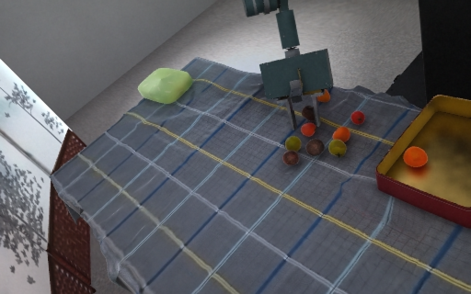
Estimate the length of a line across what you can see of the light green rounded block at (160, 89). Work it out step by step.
Actual span ~ 14.6 cm
Edges: (150, 100), (180, 70)
Span in pixels = sqrt((180 - 150)**2 + (100 - 70)**2) = 42 px
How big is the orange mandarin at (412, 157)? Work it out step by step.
Actual span ~ 4.2 cm
Edges: (404, 157), (427, 157)
Span in pixels = 427 - 404 = 23 px
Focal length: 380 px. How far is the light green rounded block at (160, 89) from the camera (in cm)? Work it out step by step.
Depth = focal length * actual span / span in pixels = 380 * 14.6 / 42 = 132.1 cm
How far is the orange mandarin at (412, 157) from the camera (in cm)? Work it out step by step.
Depth = focal length * actual span / span in pixels = 380 * 4.2 / 23 = 69.4 cm
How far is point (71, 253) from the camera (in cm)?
161.1
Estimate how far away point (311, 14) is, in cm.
264.4
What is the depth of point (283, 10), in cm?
82.7
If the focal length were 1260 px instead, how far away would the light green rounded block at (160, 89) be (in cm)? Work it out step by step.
Depth = focal length * actual span / span in pixels = 1260 * 14.6 / 42 = 438.0 cm
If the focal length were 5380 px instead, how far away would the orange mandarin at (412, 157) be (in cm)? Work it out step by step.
Depth = focal length * actual span / span in pixels = 5380 * 4.2 / 23 = 982.4 cm
